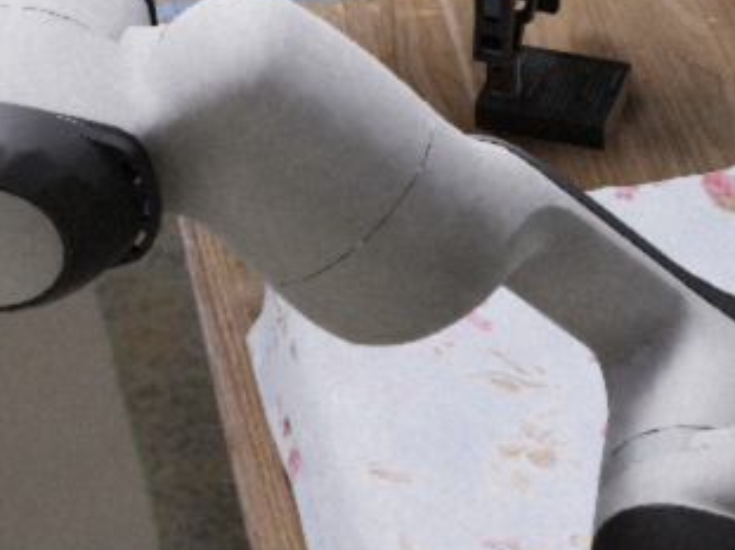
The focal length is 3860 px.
What's the camera depth reading for pixel (83, 364)? Roughly is fine.
Answer:
The estimated depth of pixel (83, 364) from the camera is 3.8 m.
I need to know: is the flat black package at (573, 88) over 1.8 m from the camera? Answer yes or no.
Answer:
Yes
At what distance from the camera does pixel (81, 336) appear? Roughly is fine.
Answer:
The z-distance from the camera to pixel (81, 336) is 3.8 m.
If I'm looking through this camera, how far away is pixel (258, 475)? Roughly is fine.
Answer:
The camera is separated from pixel (258, 475) by 2.4 m.
Could you estimate how far pixel (315, 289) is from the camera? Roughly is fine.
Answer:
Along the camera's viewing axis, pixel (315, 289) is 1.7 m out.
What's the depth to pixel (410, 27)? Roughly is fine.
Answer:
The image puts pixel (410, 27) at a depth of 2.7 m.
